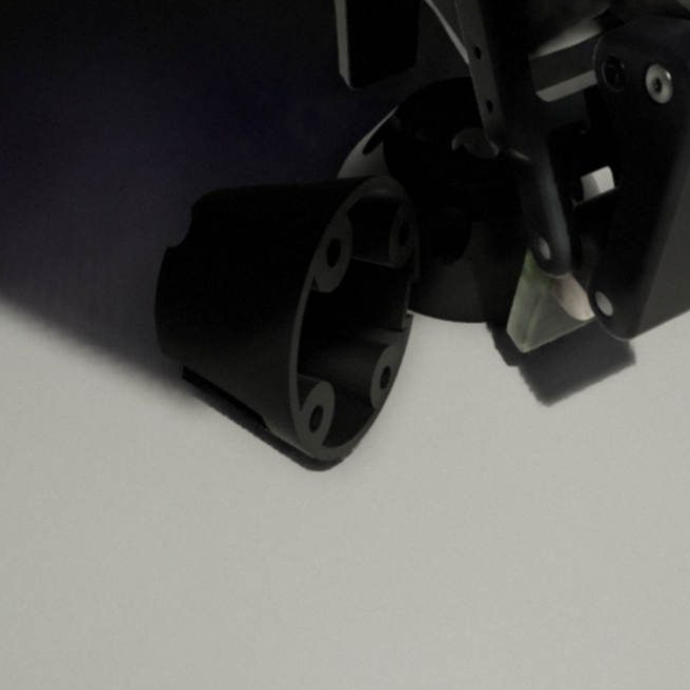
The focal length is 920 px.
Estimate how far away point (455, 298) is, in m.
0.231
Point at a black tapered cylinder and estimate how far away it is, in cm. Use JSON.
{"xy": [302, 277], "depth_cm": 17.1}
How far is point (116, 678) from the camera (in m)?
0.195
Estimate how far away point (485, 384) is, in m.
0.227
